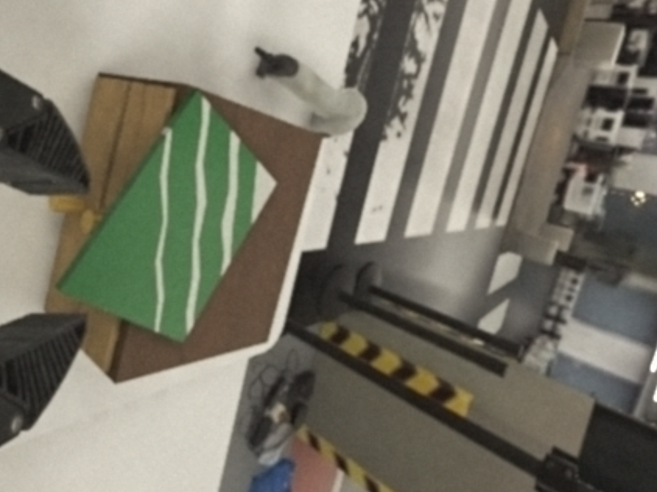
please estimate depth for the green striped slab near (200,198)
A. 0.562 m
B. 0.152 m
C. 0.079 m
D. 0.292 m
D
Which is closest to the camera between the barcode scanner near (310,86) and pixel (129,251)?
A. the barcode scanner near (310,86)
B. pixel (129,251)
B
How far into the scene is pixel (187,260), counting from the camera?
A. 0.518 m
B. 0.886 m
C. 0.177 m
D. 0.302 m
D
What's the distance to pixel (63,234) from the camera position?
A. 0.171 m
B. 0.324 m
C. 0.090 m
B
Pixel (22,284) — depth?
A. 0.323 m
B. 0.558 m
A
How far off is pixel (84,349) from whoever took this picture?
A. 0.568 m
B. 0.303 m
B
Has pixel (243,130) got more than 0.2 m of space between it and the camera?
A. Yes
B. No
A
How far is the green striped slab near (200,198) located from pixel (84,349)?
A. 0.144 m
B. 0.325 m
C. 0.096 m
D. 0.217 m
A
